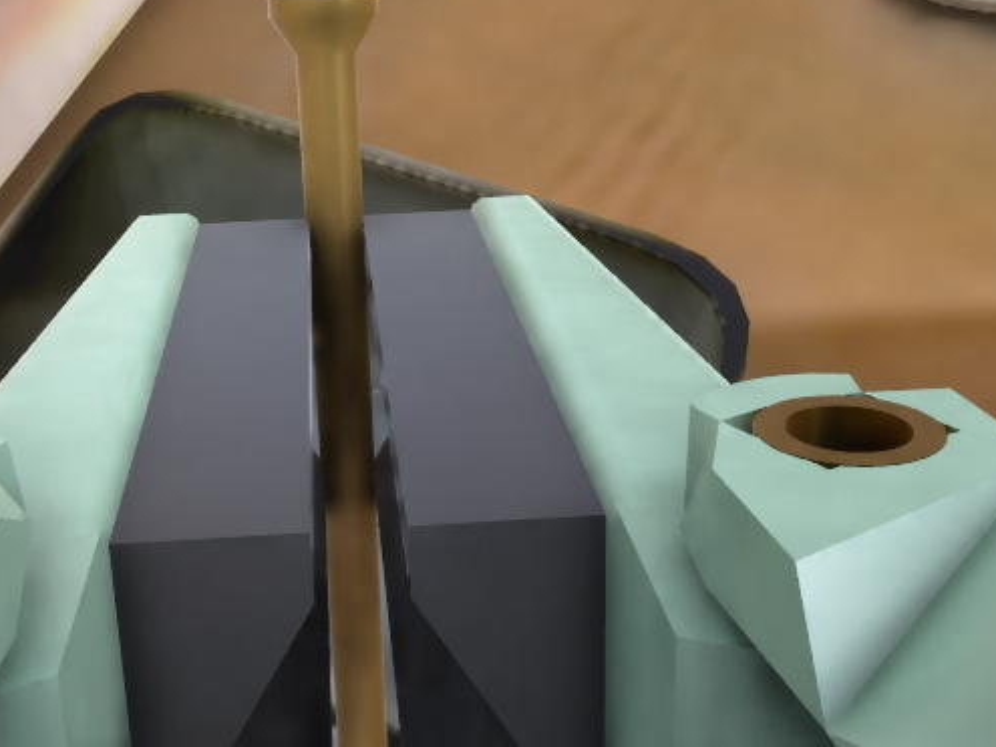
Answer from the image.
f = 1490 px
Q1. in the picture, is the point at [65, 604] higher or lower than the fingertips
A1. lower

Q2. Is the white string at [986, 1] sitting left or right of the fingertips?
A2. right

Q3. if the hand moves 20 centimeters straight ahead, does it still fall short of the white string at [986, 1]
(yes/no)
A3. no

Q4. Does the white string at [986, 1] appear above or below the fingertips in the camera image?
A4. above

